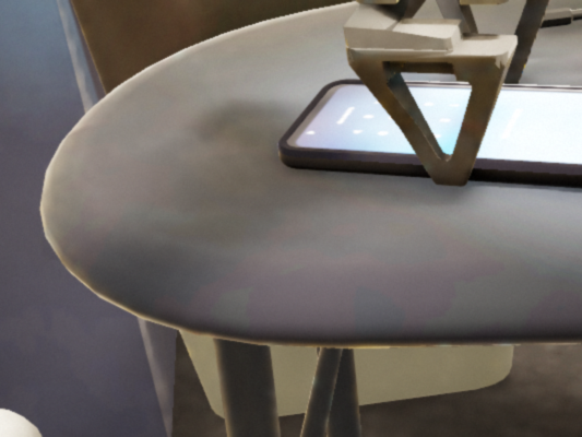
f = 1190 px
How far is pixel (482, 175) to the black cable near (558, 16)? Tell me briefly.
Looks like 17.7 centimetres.
How far is pixel (284, 339) to pixel (385, 70)? Tell me briefly.
Looks like 11.8 centimetres.
How far is pixel (208, 225) to pixel (333, 101)? Tell me briefly.
Looks like 11.0 centimetres.
How far is pixel (135, 113) to pixel (1, 202)? Tell me briefly.
Looks like 26.4 centimetres.
How far away from the viewer does the black cable near (558, 16) sit? Answer in a sentence.
Its depth is about 65.7 centimetres.
Say the depth of pixel (284, 339). Tell me briefly.
Roughly 47.5 centimetres from the viewpoint.
